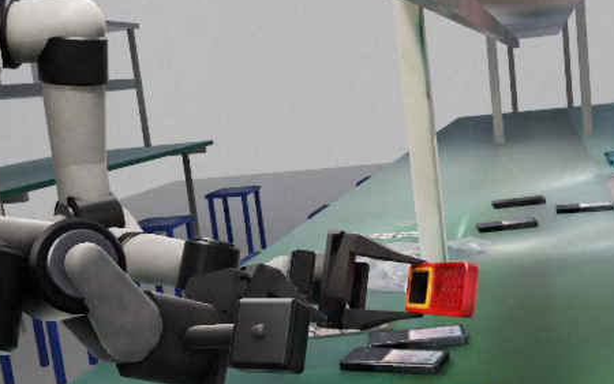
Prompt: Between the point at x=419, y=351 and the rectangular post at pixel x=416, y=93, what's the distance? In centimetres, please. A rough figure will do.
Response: 50

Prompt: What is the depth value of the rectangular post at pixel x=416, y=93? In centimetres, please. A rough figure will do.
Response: 130

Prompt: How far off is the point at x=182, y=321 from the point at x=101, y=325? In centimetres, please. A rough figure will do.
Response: 5

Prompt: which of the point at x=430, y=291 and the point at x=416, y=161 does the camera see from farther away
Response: point at x=416, y=161

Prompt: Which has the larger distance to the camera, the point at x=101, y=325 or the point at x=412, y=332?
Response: point at x=412, y=332

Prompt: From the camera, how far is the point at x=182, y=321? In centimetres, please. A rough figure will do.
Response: 52

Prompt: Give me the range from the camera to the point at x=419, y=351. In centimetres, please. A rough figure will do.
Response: 95

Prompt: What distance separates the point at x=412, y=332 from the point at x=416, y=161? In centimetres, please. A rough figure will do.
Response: 38

